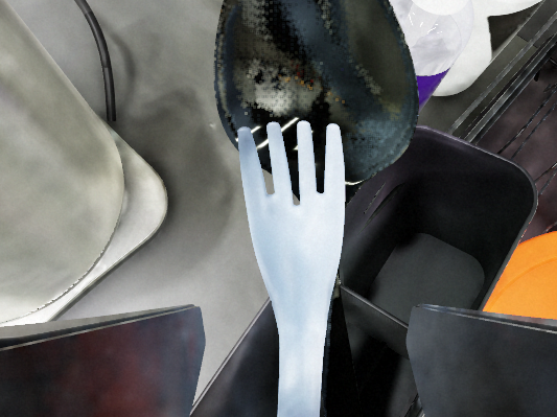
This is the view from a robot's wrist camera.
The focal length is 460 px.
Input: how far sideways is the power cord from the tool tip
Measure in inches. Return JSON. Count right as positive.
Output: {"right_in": -5.5}
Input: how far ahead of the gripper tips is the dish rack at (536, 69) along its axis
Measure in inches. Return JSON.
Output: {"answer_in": 9.9}
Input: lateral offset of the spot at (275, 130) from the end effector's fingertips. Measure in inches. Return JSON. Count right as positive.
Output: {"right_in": -0.3}
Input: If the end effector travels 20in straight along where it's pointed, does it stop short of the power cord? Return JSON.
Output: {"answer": false}
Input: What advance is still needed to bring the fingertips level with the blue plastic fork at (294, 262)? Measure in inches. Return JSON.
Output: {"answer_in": 1.6}
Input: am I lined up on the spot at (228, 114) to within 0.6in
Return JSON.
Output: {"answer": false}
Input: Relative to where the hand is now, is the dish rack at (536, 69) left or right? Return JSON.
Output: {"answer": "right"}
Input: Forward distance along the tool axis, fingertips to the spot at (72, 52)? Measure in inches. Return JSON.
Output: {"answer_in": 10.9}
